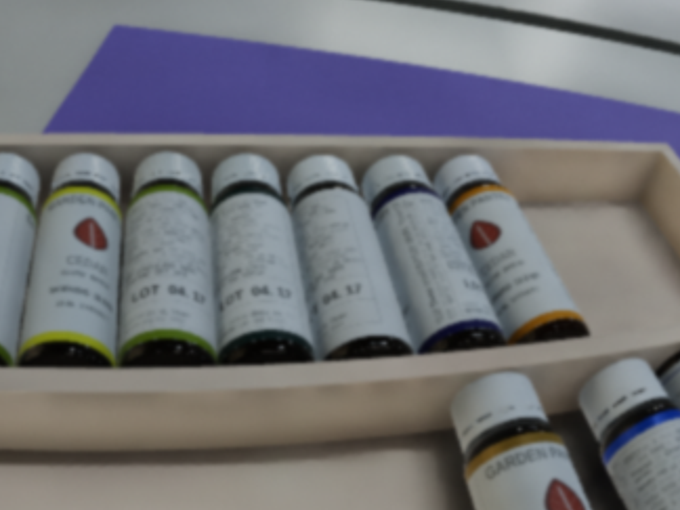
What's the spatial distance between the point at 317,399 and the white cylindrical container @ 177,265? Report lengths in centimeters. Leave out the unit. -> 4.9
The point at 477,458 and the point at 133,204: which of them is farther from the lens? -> point at 133,204
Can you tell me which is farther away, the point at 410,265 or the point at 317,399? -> point at 410,265
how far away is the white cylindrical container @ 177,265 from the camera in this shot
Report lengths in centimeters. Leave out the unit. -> 17.4
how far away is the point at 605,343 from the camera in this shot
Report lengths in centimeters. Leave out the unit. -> 17.2
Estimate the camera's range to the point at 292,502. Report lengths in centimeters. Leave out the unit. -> 15.8
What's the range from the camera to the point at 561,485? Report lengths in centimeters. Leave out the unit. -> 14.1
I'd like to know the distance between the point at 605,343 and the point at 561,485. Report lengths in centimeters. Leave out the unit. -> 4.5
